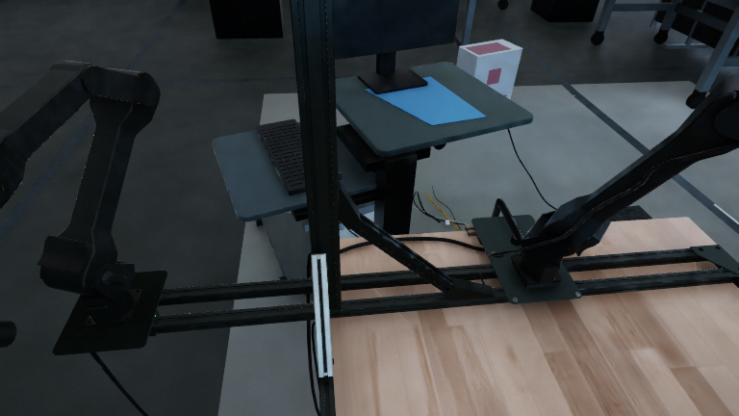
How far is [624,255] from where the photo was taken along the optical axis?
804 mm

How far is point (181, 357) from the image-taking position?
1.471 metres

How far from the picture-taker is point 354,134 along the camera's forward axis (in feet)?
4.175

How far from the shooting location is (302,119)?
0.477 meters

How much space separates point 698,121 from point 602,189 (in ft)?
0.490

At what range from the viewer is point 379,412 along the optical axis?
587 millimetres

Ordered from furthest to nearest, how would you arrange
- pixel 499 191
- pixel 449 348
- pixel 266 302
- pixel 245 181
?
pixel 499 191, pixel 266 302, pixel 245 181, pixel 449 348

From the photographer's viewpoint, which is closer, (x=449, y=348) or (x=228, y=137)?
(x=449, y=348)

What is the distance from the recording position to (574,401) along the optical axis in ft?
1.989

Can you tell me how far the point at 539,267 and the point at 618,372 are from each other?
0.183 metres

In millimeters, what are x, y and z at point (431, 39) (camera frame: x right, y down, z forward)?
(216, -583, 1515)

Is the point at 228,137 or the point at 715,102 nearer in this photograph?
the point at 715,102

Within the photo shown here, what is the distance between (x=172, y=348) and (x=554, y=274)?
1.315 metres

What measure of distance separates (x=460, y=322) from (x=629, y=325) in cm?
27.5

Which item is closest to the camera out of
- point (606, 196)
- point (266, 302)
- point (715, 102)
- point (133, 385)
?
point (715, 102)

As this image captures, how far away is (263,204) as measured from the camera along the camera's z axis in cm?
118.1

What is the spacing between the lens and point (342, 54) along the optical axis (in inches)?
55.32

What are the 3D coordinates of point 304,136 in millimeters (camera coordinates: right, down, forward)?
(-73, -81, 490)

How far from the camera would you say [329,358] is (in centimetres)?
59.0

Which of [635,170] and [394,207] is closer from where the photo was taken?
[635,170]

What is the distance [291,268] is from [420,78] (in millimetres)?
859

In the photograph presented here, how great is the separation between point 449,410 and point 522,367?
135 mm

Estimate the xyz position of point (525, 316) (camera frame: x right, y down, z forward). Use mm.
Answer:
(257, 178, 717)
